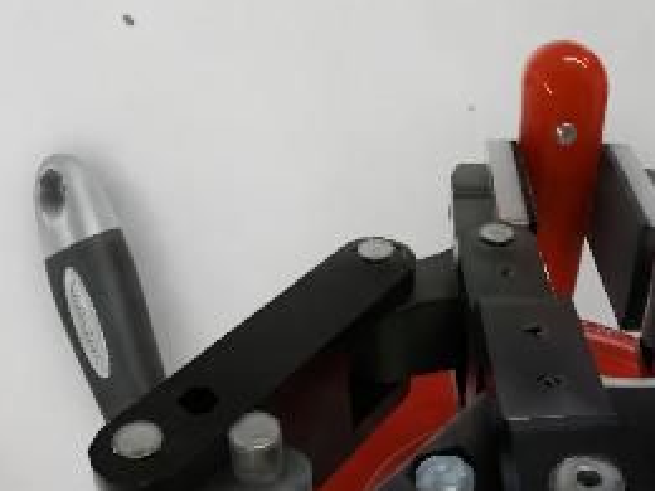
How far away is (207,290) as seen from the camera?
0.282 metres

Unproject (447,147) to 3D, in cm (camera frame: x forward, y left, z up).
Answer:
(27.5, -4.0, 3.3)

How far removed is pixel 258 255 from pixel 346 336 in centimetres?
17.5

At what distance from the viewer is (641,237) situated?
0.130 m

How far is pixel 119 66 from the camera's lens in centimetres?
28.4

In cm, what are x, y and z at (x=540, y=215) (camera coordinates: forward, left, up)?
(16.2, -4.2, 0.6)

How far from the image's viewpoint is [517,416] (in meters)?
0.084

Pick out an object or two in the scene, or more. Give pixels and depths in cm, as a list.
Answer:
- black serving spoon (79, 250): 26.1 cm

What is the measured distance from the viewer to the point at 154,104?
283 millimetres

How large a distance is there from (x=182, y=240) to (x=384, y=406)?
17.0 cm

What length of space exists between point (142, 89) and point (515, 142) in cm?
16.5

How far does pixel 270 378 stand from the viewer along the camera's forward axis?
0.321ft

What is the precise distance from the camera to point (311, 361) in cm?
10.2

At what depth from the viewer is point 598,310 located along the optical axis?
0.890 feet
